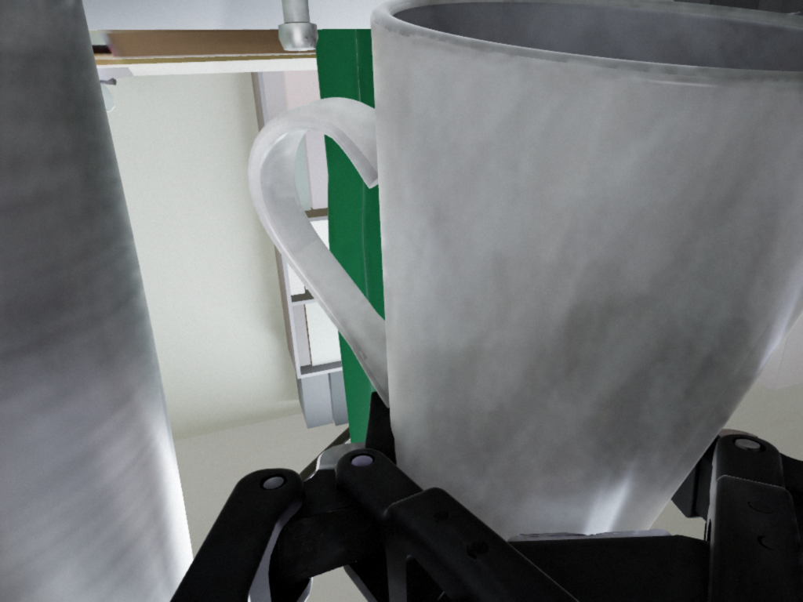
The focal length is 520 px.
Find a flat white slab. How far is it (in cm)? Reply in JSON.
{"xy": [303, 33], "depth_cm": 15.2}
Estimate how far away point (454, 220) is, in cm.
7.4
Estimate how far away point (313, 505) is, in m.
0.11
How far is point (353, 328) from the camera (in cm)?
14.6
